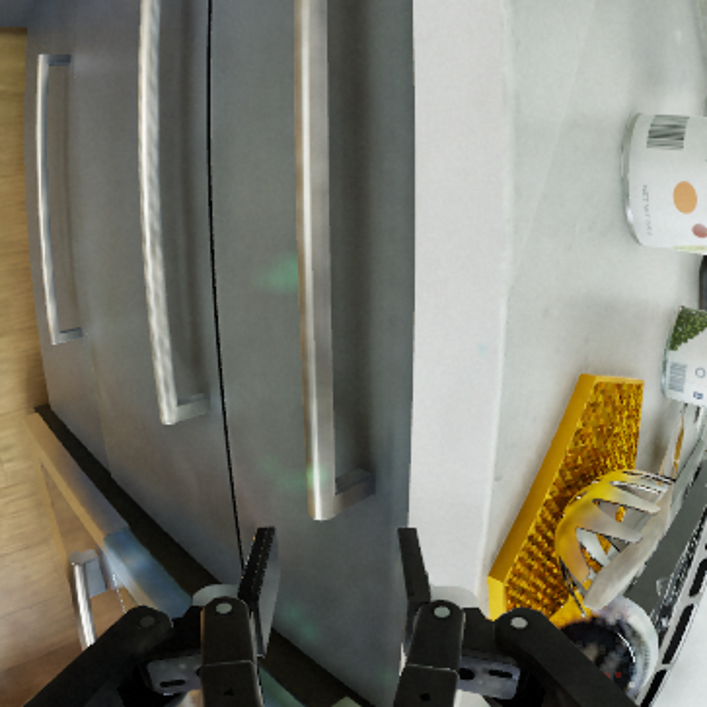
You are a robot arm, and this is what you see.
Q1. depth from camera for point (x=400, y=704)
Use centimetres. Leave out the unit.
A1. 8.8

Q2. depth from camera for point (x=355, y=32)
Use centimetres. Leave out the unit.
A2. 20.8

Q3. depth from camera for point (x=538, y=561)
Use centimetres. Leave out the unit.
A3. 22.2

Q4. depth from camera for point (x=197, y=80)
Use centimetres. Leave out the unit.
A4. 30.3

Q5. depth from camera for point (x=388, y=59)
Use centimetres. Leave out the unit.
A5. 20.0

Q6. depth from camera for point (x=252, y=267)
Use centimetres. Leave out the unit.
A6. 29.5

